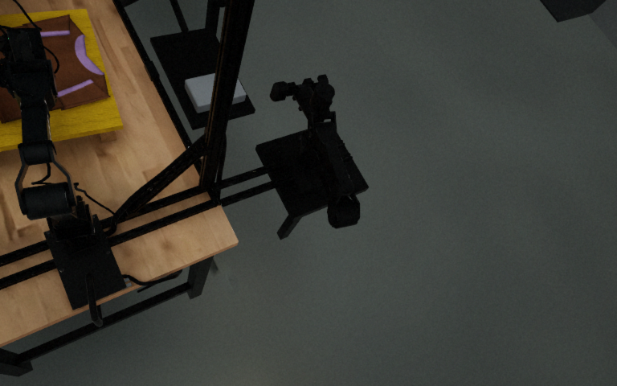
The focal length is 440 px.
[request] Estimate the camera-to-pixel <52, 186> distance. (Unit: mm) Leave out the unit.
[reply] 751
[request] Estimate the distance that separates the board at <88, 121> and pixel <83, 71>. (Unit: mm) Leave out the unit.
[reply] 163
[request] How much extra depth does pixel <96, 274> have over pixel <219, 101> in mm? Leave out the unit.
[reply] 183
